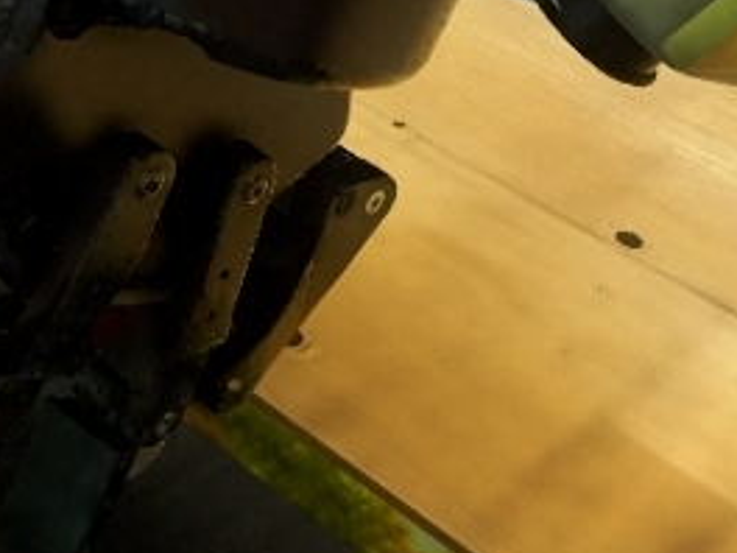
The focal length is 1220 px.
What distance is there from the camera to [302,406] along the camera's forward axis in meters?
0.316

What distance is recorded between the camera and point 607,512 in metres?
0.309

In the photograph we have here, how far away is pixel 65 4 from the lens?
0.160 meters

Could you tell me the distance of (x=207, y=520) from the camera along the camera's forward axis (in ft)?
4.533

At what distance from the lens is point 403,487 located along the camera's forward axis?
0.988 ft

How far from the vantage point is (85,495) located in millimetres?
238

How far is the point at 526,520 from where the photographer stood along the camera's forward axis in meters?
0.301

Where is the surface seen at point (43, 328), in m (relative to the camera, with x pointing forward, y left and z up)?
(0.184, 0.050, -0.008)

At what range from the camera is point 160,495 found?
1.396 meters

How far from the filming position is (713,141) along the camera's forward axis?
47.4cm

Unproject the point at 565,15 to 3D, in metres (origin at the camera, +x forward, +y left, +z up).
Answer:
(0.116, -0.018, 0.024)

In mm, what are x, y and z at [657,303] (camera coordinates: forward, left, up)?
(385, -88, -9)
